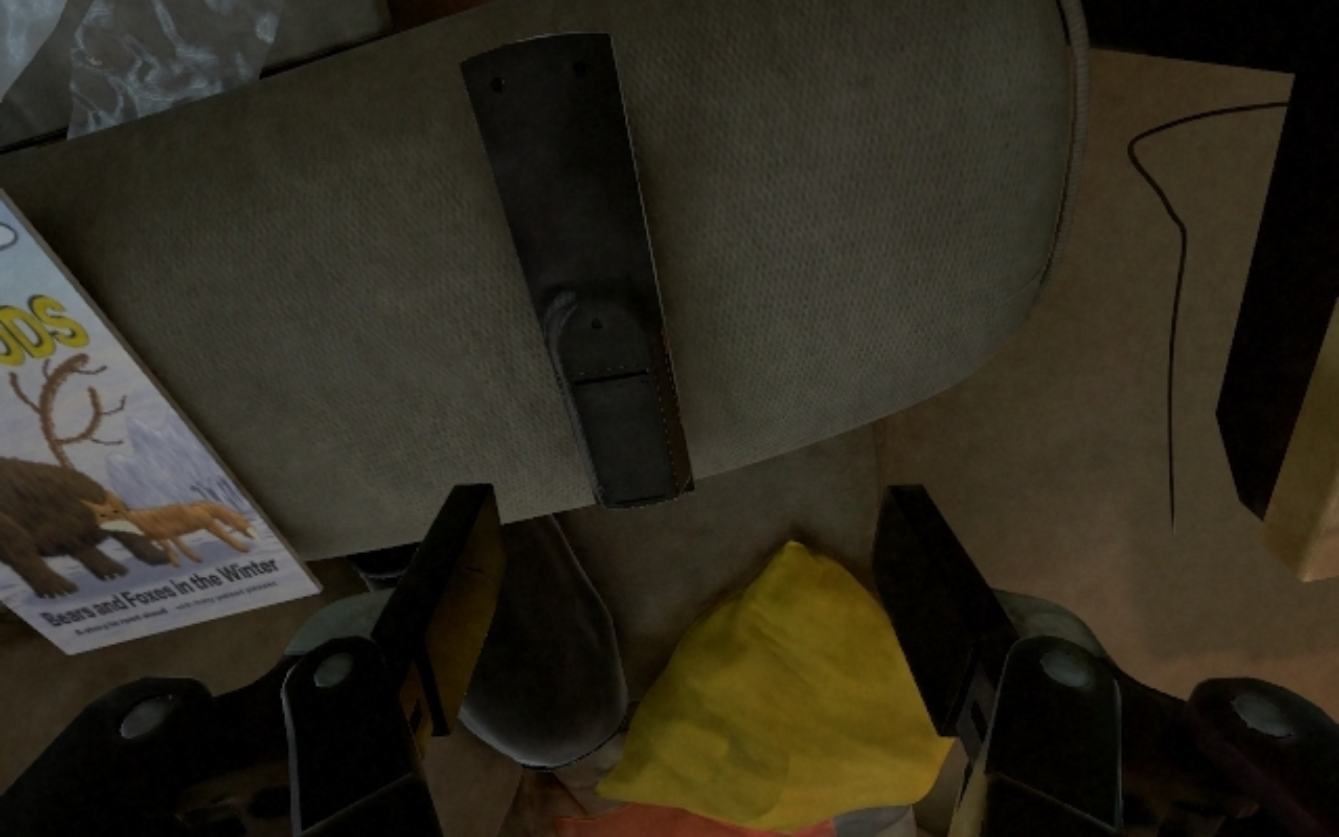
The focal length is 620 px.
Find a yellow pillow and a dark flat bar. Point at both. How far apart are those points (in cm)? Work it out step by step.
Yellow pillow: at (852, 733), depth ~ 69.6 cm
Dark flat bar: at (559, 114), depth ~ 20.1 cm
Difference across the image ~ 51.3 cm
Depth difference = 69.6 - 20.1 = 49.5 cm
Total distance = sqrt(difference across the image**2 + depth difference**2) = sqrt(51.3**2 + 49.5**2) = 71.3 cm
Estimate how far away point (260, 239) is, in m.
0.242
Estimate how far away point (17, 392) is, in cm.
25.8
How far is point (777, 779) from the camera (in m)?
0.691
